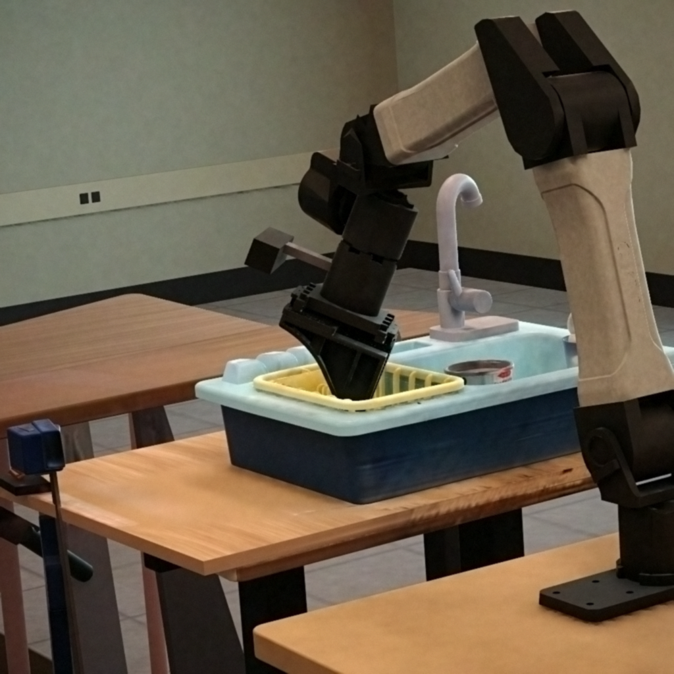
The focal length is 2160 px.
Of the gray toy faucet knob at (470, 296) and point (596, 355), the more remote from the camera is the gray toy faucet knob at (470, 296).
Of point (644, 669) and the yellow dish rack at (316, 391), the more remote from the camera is the yellow dish rack at (316, 391).
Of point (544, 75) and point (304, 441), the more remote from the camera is point (304, 441).
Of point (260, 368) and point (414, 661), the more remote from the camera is point (260, 368).
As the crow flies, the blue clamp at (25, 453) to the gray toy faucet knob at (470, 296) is 0.48 meters.
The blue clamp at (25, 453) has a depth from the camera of 1.96 meters.
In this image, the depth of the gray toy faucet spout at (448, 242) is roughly 2.18 meters.
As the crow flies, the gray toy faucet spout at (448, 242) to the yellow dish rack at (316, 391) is 0.24 meters.
